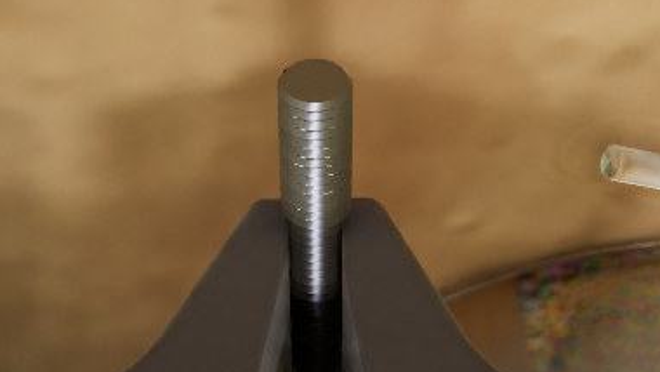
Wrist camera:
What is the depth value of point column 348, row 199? The camera is 130mm from point column 348, row 199.
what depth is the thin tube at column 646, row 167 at 235mm.
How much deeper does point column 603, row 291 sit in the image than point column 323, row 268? By about 126mm.
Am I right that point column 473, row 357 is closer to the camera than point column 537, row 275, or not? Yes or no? yes
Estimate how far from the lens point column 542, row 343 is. Roughly 258mm from the viewpoint.
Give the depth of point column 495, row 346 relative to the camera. Roughly 261mm.
